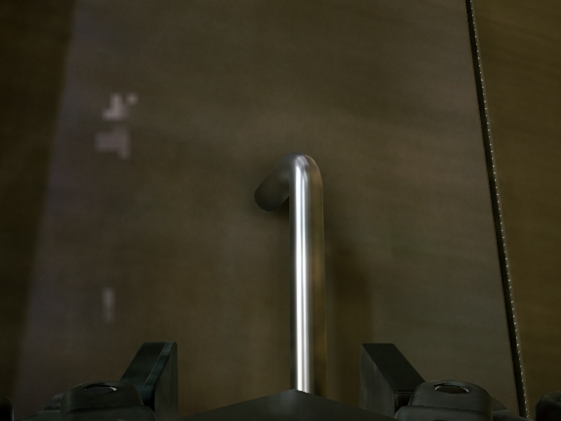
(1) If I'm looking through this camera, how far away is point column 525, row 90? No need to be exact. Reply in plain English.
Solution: Looking through the camera, point column 525, row 90 is about 11 inches away.
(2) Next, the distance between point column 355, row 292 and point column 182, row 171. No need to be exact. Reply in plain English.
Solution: A string stretched from point column 355, row 292 to point column 182, row 171 would measure 2 inches.
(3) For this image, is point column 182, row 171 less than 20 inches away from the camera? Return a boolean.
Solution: true
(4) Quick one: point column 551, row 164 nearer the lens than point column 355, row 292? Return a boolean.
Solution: false
